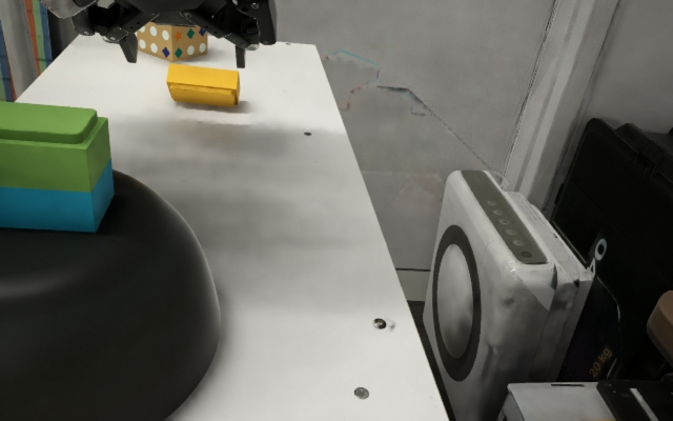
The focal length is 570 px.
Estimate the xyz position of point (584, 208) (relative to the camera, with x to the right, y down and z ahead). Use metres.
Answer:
(0.560, -0.004, 1.297)

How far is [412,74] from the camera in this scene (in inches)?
54.99

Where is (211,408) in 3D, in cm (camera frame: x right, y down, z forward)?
(-5.5, 8.7, 25.2)

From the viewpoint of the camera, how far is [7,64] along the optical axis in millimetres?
1109

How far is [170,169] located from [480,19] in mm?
1099

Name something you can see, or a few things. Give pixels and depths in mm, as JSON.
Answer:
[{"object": "green toy brick", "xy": [35, 135], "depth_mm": 217}, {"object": "yellow toy brick", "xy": [184, 77], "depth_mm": 530}, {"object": "blue toy brick", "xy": [43, 216], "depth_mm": 232}, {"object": "air purifier", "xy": [532, 312], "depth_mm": 1052}]

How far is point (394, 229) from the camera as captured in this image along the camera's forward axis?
1635 mm

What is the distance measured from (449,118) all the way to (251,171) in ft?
3.601

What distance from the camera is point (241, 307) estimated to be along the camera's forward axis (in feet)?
1.020

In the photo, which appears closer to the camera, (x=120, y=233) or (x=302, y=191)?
(x=120, y=233)

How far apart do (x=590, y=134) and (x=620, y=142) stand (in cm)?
9.8

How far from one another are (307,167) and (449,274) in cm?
88.4

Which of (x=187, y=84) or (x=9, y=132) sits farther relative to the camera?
(x=187, y=84)

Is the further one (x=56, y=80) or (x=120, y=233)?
(x=56, y=80)

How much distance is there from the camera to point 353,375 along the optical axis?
0.916 feet

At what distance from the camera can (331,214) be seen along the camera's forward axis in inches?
16.04

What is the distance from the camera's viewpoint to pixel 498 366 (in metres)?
1.116

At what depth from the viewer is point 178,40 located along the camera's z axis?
0.642 metres
